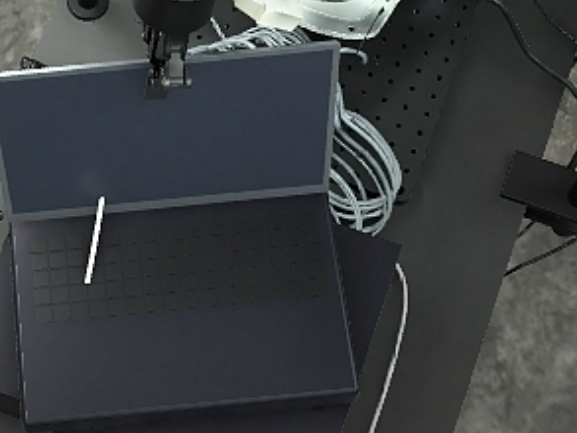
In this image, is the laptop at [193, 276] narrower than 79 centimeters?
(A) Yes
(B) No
A
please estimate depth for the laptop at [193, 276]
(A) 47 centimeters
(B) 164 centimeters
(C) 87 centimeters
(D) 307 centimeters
B
